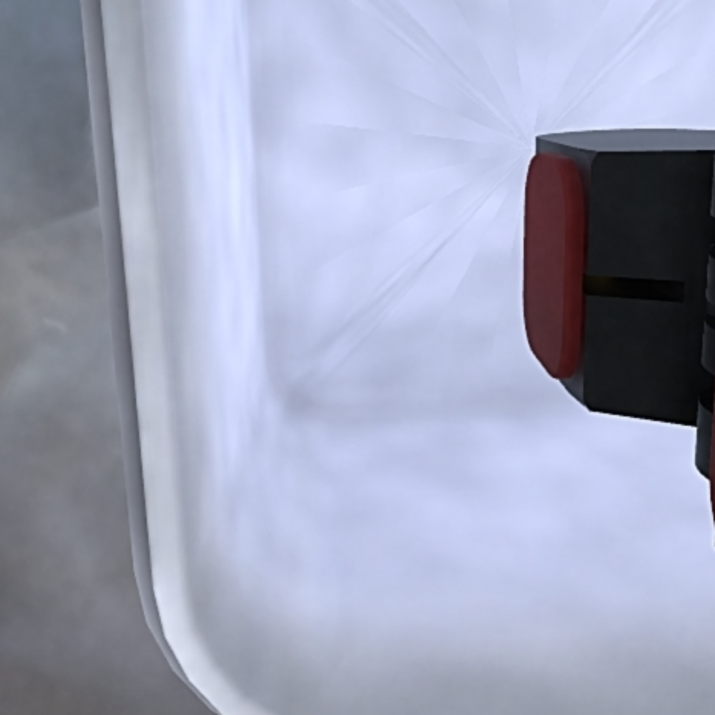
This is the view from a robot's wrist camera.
Now find how far the surface at column 264, row 242 is from the surface at column 196, row 691.
[1] 0.118 m
[2] 0.204 m
Answer:
1
Which is closer to the camera if you compare the surface at column 264, row 242 and the surface at column 498, row 538?
[1] the surface at column 498, row 538
[2] the surface at column 264, row 242
Answer:
1
How far is it from the surface at column 80, row 620 over to the surface at column 498, row 538?
[1] 0.069 m
[2] 0.133 m
[3] 0.036 m
[4] 0.018 m
Answer:
2
